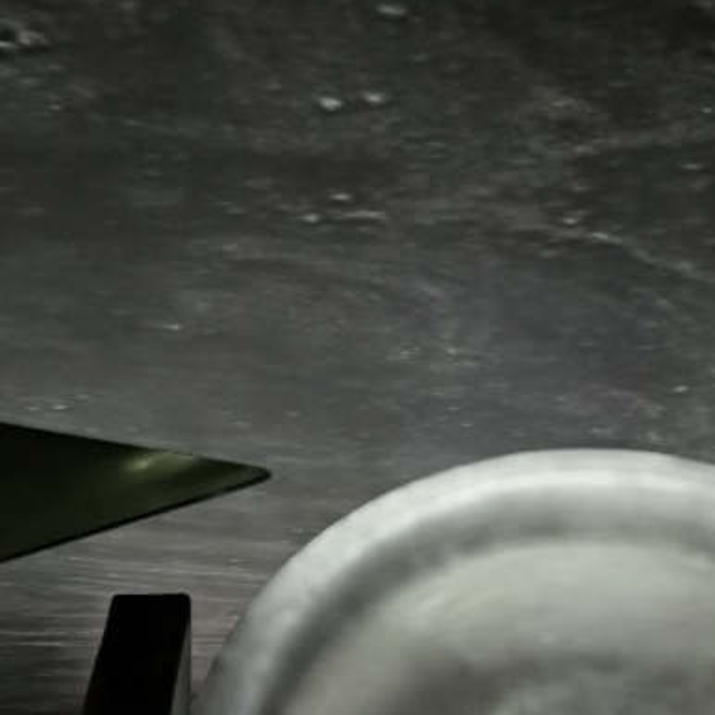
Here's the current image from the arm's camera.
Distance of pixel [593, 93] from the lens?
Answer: 19.0 cm.
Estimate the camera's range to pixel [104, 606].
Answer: 47.9 cm.
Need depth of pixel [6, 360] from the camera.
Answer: 26.2 cm.
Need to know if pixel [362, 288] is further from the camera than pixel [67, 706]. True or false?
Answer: False.
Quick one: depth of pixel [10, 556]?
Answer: 40.6 cm.
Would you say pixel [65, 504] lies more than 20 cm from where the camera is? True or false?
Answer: True.
